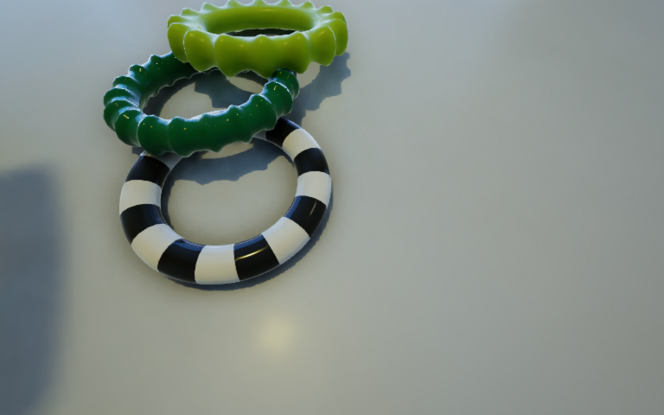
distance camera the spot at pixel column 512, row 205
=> I'd estimate 93 millimetres.
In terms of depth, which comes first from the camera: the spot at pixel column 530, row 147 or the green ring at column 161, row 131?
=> The green ring at column 161, row 131 sits closer.
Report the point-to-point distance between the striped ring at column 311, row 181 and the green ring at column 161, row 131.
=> Roughly 43 millimetres.
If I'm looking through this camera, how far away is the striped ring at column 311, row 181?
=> 85 millimetres from the camera.
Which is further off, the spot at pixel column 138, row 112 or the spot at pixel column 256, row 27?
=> The spot at pixel column 256, row 27 is further.
